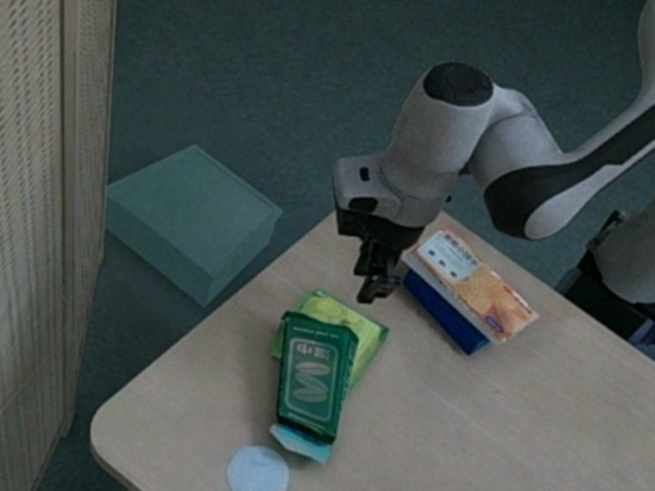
(1) Can you estimate how long the dark green package located at x=307, y=430 is?
Solution: Around 7.0 inches, longest side.
(2) Edge to edge, how wide is the dark green package located at x=307, y=430?
Solution: 3.4 inches, roughly.
(3) Guess how far the orange biscuit package located at x=465, y=273 is from the lens.
Solution: Looks like 44.9 inches.
(4) What is the length of the orange biscuit package located at x=465, y=273 at its widest or tallest, whichever is longer?
Solution: Probably 8.0 inches.
(5) Need depth of the plain blue box located at x=414, y=281 from the camera.
Solution: I'd estimate 45.4 inches.
